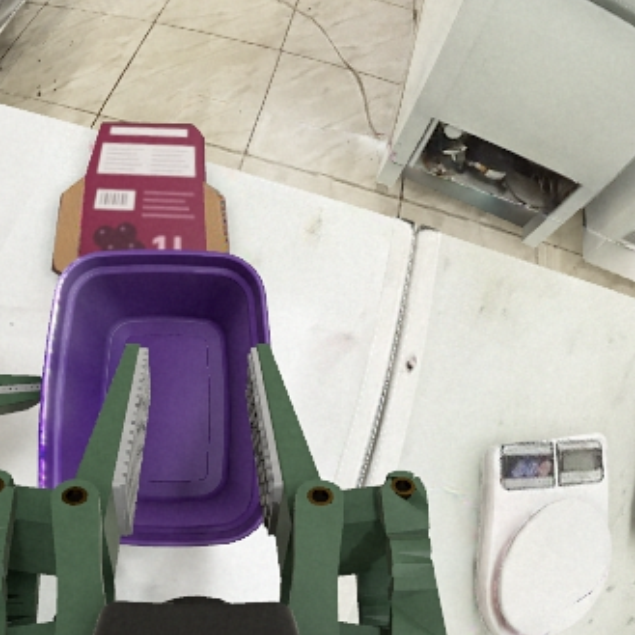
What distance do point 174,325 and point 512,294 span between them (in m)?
0.320

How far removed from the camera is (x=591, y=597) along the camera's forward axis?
36.1cm

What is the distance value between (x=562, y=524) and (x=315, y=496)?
0.365 m

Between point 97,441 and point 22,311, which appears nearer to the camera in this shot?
point 97,441

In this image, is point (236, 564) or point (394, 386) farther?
point (394, 386)

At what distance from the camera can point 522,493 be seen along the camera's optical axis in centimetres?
38.6

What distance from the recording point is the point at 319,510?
0.353ft

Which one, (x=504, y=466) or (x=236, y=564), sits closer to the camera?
(x=236, y=564)

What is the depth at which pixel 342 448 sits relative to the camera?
395 mm

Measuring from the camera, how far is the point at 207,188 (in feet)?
1.386

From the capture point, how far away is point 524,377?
1.469 feet

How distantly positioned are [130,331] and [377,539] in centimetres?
26.2

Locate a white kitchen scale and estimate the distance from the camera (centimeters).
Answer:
[552,552], 36.7 centimeters

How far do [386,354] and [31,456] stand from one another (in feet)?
0.978

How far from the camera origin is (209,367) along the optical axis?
1.101 ft

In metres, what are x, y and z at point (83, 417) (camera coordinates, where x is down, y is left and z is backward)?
(0.067, 0.138, -0.282)

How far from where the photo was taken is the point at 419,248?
0.464 meters

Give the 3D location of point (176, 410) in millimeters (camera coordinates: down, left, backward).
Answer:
(64, 90, -321)
